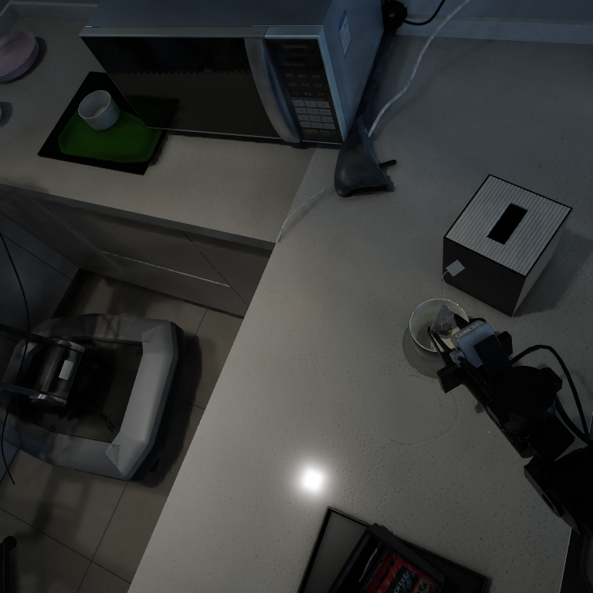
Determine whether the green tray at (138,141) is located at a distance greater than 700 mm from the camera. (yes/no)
Yes
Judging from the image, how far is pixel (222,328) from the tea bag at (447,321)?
Roughly 1337 mm.
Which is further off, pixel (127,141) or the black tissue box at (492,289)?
pixel (127,141)
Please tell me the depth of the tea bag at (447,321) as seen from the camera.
Around 690 mm.
